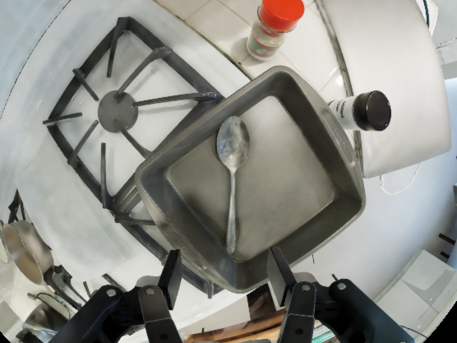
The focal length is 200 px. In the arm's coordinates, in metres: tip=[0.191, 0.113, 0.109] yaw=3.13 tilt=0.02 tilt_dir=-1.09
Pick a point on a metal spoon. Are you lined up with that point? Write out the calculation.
Metal spoon: at (233, 138)
Spot straight below the gripper: (222, 197)
Error right in the picture ≈ 0.012 m
Error up in the picture ≈ 0.077 m
Picture right, in the arm's axes = (cos(yaw), sin(yaw)) = (cos(3.13), sin(3.13)) = (-1.000, 0.012)
Picture up, in the arm's axes = (-sin(yaw), cos(yaw)) = (-0.012, -1.000)
Move = error right * picture right + error up * picture up = 0.012 * (-1.000, 0.012) + 0.077 * (-0.012, -1.000) = (-0.013, -0.077) m
New position = tip + move = (0.191, 0.113) + (-0.013, -0.077) = (0.178, 0.036) m
Distance to move = sqrt((-0.013)^2 + (-0.077)^2) = 0.078 m
Lined up (within 0.02 m)? 0.078 >= 0.02, so no
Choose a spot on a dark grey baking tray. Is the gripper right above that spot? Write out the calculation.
Dark grey baking tray: at (283, 197)
Spot straight below the gripper: (222, 197)
Error right in the picture ≈ 0.081 m
Error up in the picture ≈ -0.001 m
Picture right, in the arm's axes = (cos(yaw), sin(yaw)) = (cos(3.13), sin(3.13)) = (-1.000, 0.012)
Picture up, in the arm's axes = (-sin(yaw), cos(yaw)) = (-0.012, -1.000)
Move = error right * picture right + error up * picture up = 0.081 * (-1.000, 0.012) + (-0.001) * (-0.012, -1.000) = (-0.081, 0.002) m
New position = tip + move = (0.191, 0.113) + (-0.081, 0.002) = (0.110, 0.115) m
Distance to move = sqrt((-0.081)^2 + 0.002^2) = 0.081 m
Lined up (within 0.02 m)? 0.081 >= 0.02, so no
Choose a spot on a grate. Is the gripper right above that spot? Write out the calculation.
Grate: at (211, 95)
Spot straight below the gripper: (222, 197)
Error right in the picture ≈ -0.015 m
Error up in the picture ≈ 0.134 m
Picture right, in the arm's axes = (cos(yaw), sin(yaw)) = (cos(3.13), sin(3.13)) = (-1.000, 0.012)
Picture up, in the arm's axes = (-sin(yaw), cos(yaw)) = (-0.012, -1.000)
Move = error right * picture right + error up * picture up = -0.015 * (-1.000, 0.012) + 0.134 * (-0.012, -1.000) = (0.013, -0.134) m
New position = tip + move = (0.191, 0.113) + (0.013, -0.134) = (0.204, -0.021) m
Distance to move = sqrt(0.013^2 + (-0.134)^2) = 0.135 m
Lined up (within 0.02 m)? 0.135 >= 0.02, so no
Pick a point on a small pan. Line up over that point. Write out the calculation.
Small pan: at (39, 254)
Spot straight below the gripper: (222, 197)
Error right in the picture ≈ -0.370 m
Error up in the picture ≈ -0.154 m
Picture right, in the arm's axes = (cos(yaw), sin(yaw)) = (cos(3.13), sin(3.13)) = (-1.000, 0.012)
Picture up, in the arm's axes = (-sin(yaw), cos(yaw)) = (-0.012, -1.000)
Move = error right * picture right + error up * picture up = -0.370 * (-1.000, 0.012) + (-0.154) * (-0.012, -1.000) = (0.372, 0.150) m
New position = tip + move = (0.191, 0.113) + (0.372, 0.150) = (0.563, 0.263) m
Distance to move = sqrt(0.372^2 + 0.150^2) = 0.401 m
Lined up already (within 0.02 m)? 0.401 >= 0.02, so no
